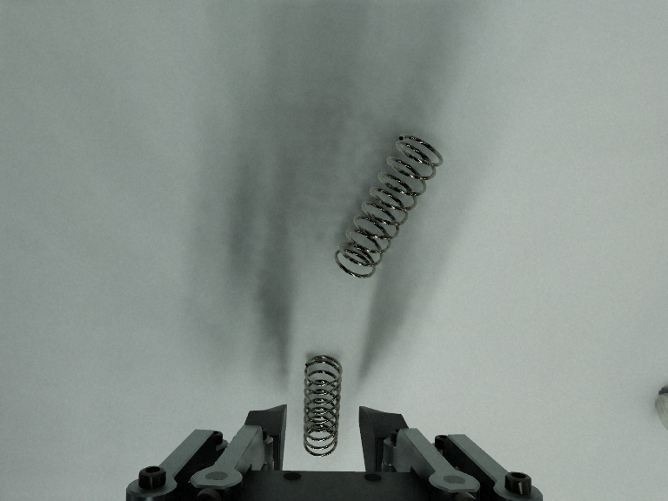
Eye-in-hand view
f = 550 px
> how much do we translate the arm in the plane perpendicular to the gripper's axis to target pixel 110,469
11 cm to the left, 4 cm down.
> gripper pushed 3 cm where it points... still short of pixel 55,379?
No.
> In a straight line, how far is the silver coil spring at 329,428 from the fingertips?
1 cm.
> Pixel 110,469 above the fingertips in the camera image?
No.
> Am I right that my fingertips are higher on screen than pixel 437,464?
Yes.
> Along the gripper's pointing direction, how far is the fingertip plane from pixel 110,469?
5 cm.
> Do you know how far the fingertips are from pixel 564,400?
11 cm.
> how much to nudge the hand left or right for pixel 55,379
12 cm to the left.
